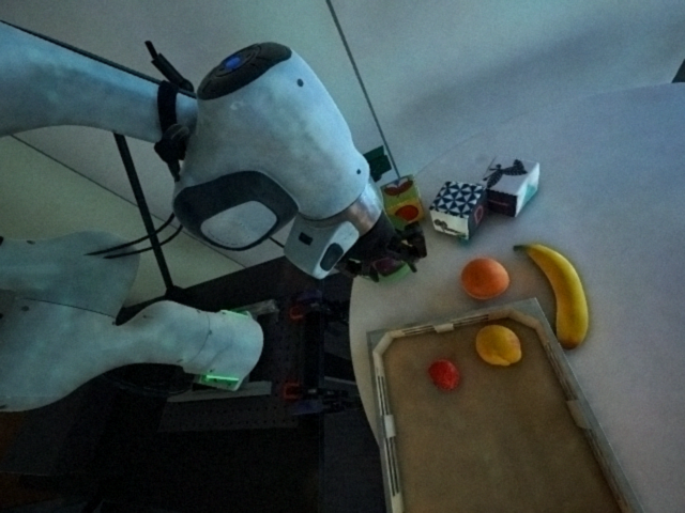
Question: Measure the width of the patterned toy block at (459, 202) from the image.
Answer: I'd estimate 106 mm.

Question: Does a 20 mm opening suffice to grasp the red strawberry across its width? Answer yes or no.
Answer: no

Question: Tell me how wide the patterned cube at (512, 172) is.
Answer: Just about 109 mm.

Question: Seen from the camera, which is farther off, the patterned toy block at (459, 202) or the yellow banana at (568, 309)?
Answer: It's the patterned toy block.

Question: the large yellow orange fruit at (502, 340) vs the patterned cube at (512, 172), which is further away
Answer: The more distant is the patterned cube.

